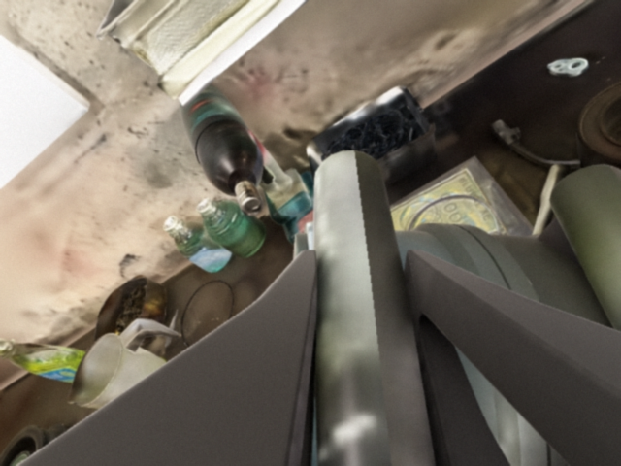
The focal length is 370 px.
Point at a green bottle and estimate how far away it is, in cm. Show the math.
Position in the image: (240, 233)
Opposite edges: (199, 201), (260, 248)
Size in pixels = √((260 - 199)² + (248 - 201)²) = 77 px
Real size ≈ 10.8 cm
Depth = focal length × real size / size in pixels = 370 × 10.8 / 77 = 51.9 cm
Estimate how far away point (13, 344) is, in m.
0.529
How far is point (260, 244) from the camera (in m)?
0.550
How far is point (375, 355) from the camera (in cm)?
6.4
